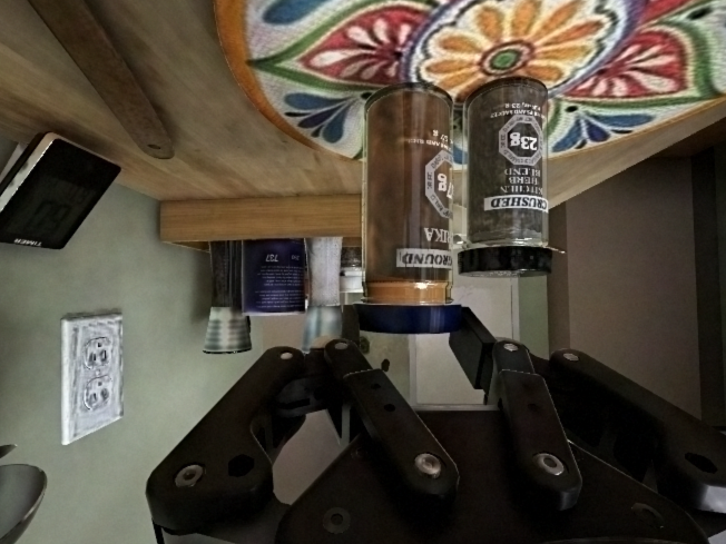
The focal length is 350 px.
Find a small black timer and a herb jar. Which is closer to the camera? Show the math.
Small black timer: at (52, 179), depth ≈ 25.4 cm
Herb jar: at (520, 138), depth ≈ 18.2 cm
Compare the depths: 18.2 < 25.4
Closer: herb jar
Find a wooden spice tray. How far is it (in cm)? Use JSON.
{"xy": [312, 223], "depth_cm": 42.6}
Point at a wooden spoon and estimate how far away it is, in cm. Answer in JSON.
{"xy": [123, 91], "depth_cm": 19.1}
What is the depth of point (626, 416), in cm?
10.0
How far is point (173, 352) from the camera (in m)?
0.48
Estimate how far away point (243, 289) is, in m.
0.46
